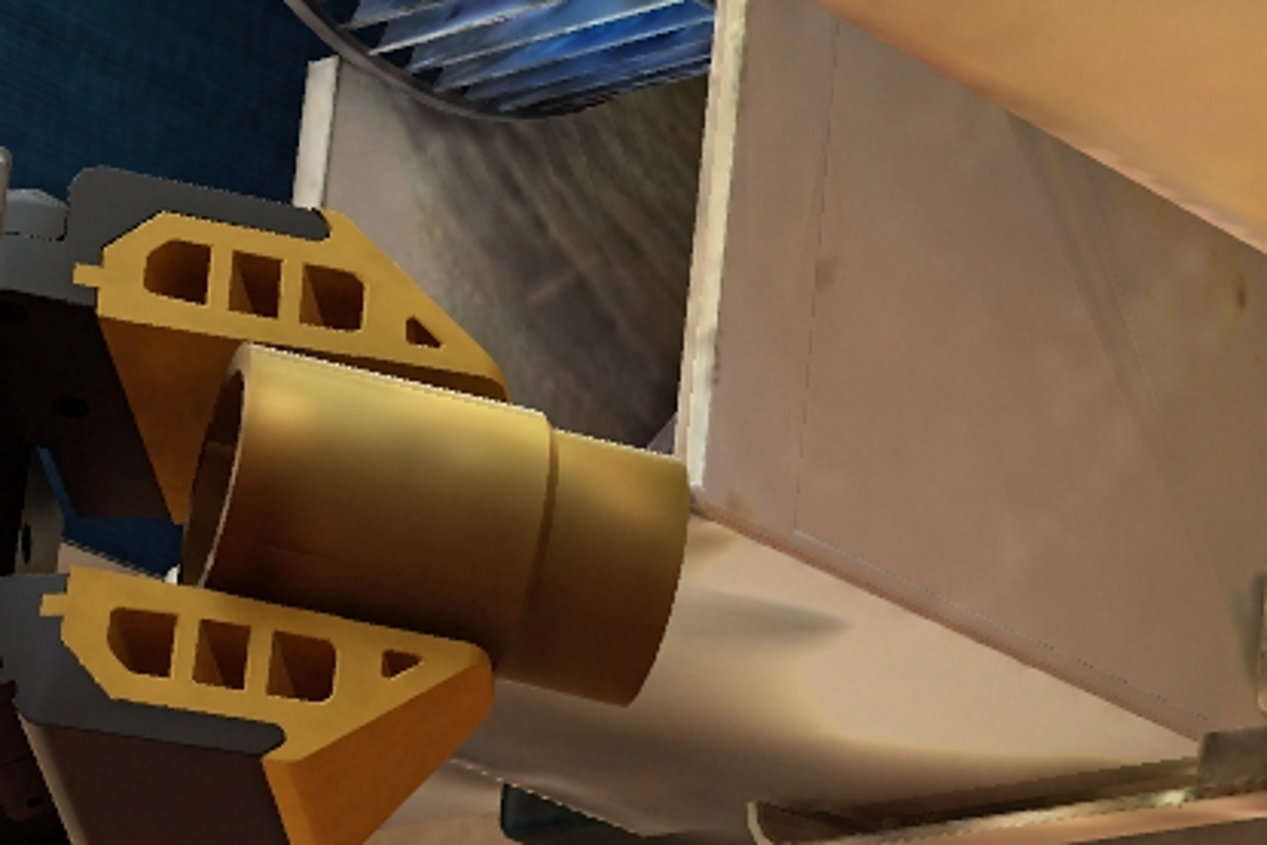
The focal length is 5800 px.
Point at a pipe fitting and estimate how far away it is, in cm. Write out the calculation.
Location: (419, 477)
Endpoints: (201, 451), (674, 592)
Span in pixels = √((674 − 201)² + (592 − 451)²) = 494 px
Real span ≈ 7.6 cm
Depth = focal length × real span / span in pixels = 5800 × 7.6 / 494 = 89.2 cm
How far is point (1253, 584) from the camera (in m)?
1.064
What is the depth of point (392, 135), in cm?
106.9
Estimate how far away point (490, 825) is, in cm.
220.7
